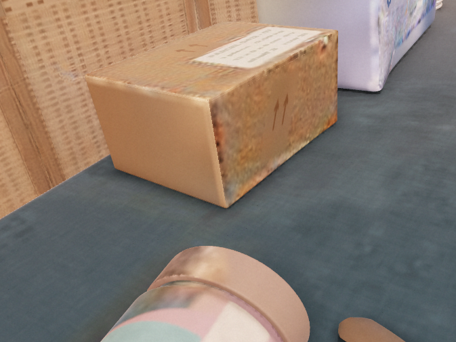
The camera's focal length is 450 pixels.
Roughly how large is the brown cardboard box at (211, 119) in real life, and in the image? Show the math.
Actual size ≈ 14.3 cm
Opposite edges: (111, 158), (337, 71)
Apparent size = √((337 - 111)² + (158 - 71)²) = 242 px
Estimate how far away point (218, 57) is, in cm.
23.8
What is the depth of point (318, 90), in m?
0.262
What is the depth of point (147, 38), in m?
1.030
